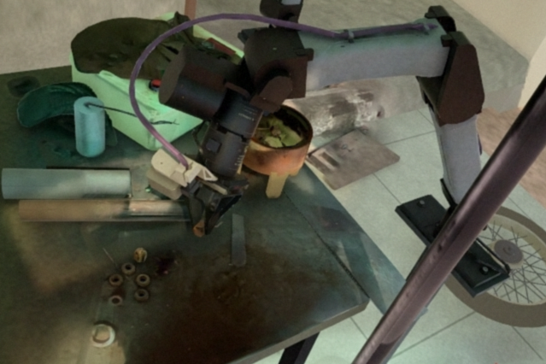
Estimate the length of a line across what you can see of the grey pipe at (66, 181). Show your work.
Physical size ~ 4.7 cm
Opposite edges: (66, 169), (66, 198)
Size in pixels = 198 - 169 = 29 px
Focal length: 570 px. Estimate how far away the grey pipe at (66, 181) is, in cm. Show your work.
Distance = focal length * physical size / size in pixels = 570 * 4.7 / 29 = 92.4 cm
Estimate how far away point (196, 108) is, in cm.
67.2
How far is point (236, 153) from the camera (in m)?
0.717
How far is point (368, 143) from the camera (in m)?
2.614
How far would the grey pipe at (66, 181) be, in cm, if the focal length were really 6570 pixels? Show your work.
Distance = focal length * physical size / size in pixels = 6570 * 4.7 / 29 = 1064.8 cm
